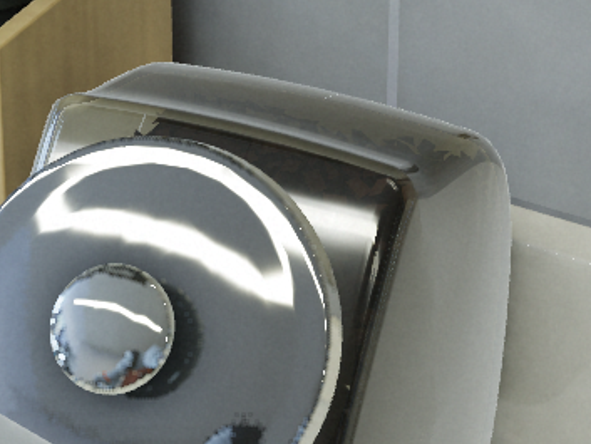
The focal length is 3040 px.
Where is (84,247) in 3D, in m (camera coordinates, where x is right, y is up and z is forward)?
(-0.067, -0.008, 0.963)

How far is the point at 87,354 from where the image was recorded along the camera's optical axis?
93.4 cm

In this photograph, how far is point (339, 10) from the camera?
111.7 centimetres

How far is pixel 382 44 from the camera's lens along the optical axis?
1114 mm

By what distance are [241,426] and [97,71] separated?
19.6 cm

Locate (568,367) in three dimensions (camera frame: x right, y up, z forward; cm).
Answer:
(10.0, -5.4, 111.5)

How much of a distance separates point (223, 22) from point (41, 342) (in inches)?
8.75

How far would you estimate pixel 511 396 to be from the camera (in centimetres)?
113.6

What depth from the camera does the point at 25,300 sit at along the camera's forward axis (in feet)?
3.171

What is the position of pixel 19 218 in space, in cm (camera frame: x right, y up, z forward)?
(-8.8, 0.1, 97.3)

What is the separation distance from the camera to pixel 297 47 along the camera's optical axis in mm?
1135

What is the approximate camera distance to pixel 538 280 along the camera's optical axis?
1103mm

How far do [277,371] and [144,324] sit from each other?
44 millimetres

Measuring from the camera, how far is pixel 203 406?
0.943 meters

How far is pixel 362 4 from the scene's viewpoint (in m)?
1.110
